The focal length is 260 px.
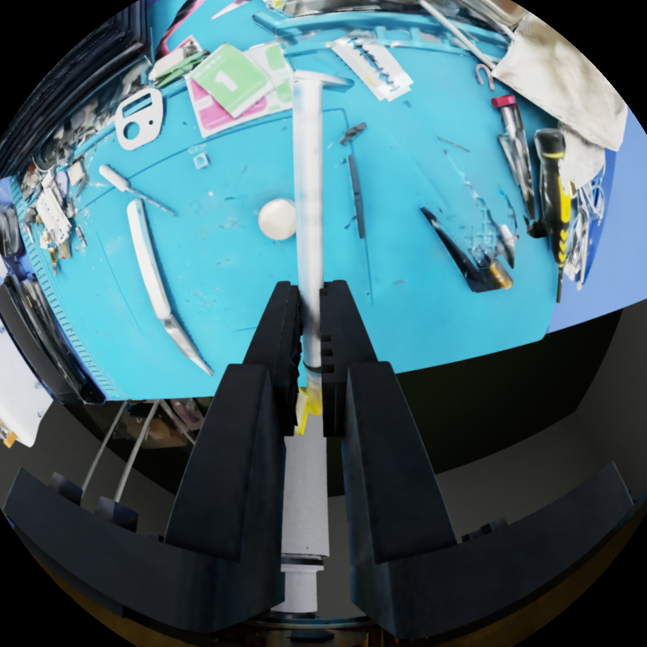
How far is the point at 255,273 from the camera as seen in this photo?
0.14m

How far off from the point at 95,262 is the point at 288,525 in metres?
0.55

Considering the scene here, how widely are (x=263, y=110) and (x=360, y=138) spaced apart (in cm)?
4.8

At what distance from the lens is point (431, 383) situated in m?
1.27

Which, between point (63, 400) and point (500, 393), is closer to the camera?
point (63, 400)

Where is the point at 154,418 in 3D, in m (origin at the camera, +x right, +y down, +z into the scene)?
(-0.891, 0.500, 1.093)

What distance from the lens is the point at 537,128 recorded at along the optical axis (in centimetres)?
8.3

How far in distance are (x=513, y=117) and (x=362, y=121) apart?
0.291 ft

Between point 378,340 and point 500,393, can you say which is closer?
point 378,340

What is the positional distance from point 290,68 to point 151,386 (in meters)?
0.25

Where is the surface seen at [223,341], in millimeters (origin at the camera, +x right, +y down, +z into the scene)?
(-66, 12, 161)

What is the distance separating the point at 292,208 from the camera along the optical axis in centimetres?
10.3

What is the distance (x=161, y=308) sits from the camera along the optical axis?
0.14 meters

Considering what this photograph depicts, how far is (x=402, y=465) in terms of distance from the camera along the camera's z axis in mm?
22

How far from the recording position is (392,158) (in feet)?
0.34

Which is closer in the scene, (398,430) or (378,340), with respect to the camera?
(398,430)

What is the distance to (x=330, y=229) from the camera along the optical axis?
0.12 m
